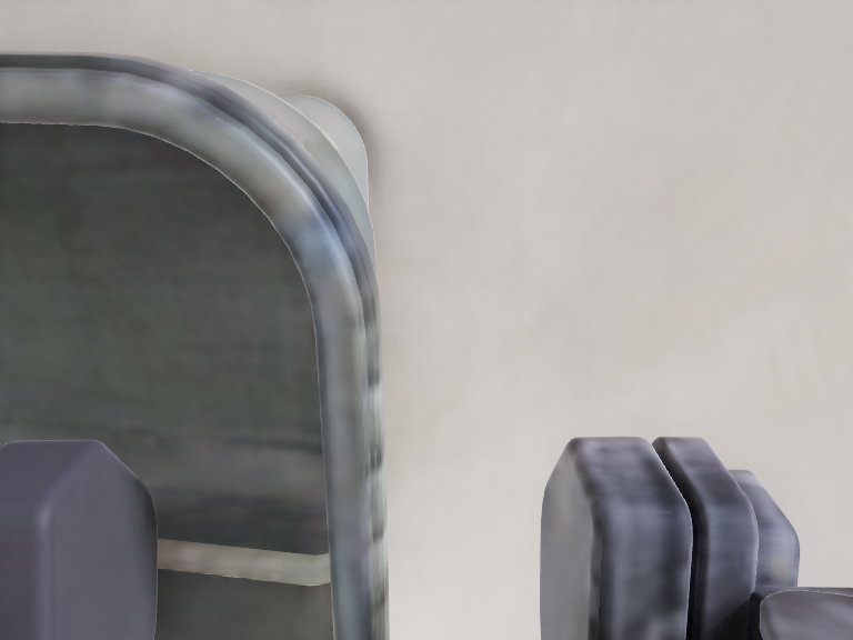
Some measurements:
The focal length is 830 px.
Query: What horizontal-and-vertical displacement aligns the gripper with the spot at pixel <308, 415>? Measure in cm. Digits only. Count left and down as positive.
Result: 1.2, -0.9
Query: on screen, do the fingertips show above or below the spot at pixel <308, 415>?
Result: below
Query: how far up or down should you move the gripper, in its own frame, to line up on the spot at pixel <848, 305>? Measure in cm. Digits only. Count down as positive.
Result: -3.0
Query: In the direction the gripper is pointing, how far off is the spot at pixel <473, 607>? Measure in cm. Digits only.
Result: 6.2
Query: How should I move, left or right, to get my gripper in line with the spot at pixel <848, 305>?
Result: right
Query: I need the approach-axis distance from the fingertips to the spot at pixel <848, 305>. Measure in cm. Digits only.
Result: 2.8
